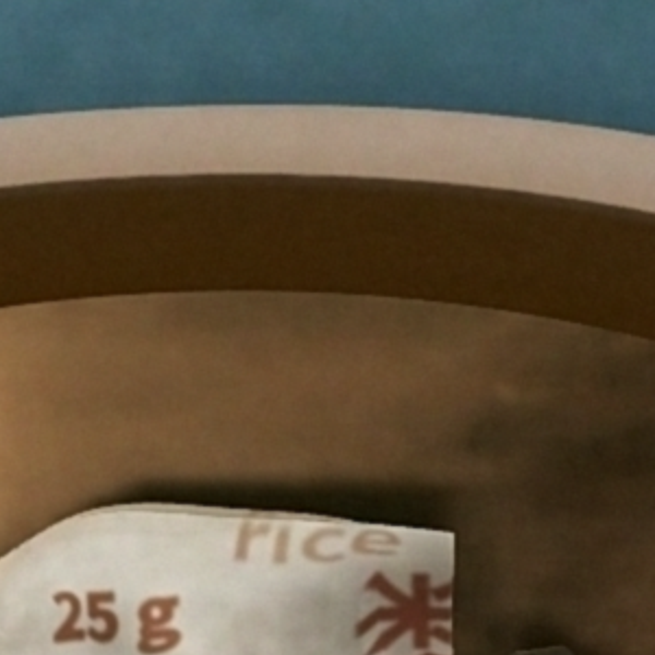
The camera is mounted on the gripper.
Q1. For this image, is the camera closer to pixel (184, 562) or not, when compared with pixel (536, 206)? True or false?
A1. false

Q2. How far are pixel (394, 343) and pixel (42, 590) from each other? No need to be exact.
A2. about 6 centimeters

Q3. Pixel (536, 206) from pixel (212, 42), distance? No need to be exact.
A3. about 5 centimeters

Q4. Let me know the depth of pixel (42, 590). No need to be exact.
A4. about 8 centimeters

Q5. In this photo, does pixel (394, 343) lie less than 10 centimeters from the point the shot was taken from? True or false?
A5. true

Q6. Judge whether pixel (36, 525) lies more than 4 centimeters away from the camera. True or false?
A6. true

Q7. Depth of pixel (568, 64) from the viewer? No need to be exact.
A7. about 6 centimeters

